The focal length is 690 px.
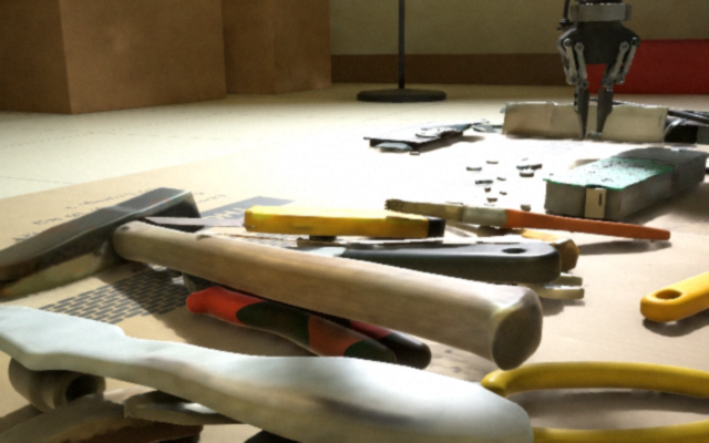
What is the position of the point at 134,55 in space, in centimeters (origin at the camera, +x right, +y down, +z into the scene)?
(-56.2, -42.4, 175.5)

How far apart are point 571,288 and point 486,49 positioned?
7.925 ft

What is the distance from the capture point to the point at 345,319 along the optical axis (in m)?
0.32

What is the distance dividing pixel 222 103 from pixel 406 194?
4.420 feet

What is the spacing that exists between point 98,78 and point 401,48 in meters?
0.82

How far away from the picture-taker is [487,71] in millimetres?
2668

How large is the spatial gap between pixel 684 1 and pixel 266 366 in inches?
98.81

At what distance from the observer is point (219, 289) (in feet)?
1.19

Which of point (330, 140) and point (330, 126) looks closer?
point (330, 140)

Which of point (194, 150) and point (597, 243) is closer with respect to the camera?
point (597, 243)

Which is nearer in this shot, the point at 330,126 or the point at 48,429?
the point at 48,429

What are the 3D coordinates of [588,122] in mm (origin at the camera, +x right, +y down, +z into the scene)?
(350, -148, 1025)

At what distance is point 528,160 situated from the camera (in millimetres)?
862

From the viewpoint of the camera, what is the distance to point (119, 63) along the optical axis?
1716mm

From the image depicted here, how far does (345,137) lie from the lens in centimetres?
109.4

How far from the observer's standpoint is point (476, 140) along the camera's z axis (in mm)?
1050

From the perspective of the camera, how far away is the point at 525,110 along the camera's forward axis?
1.06 metres
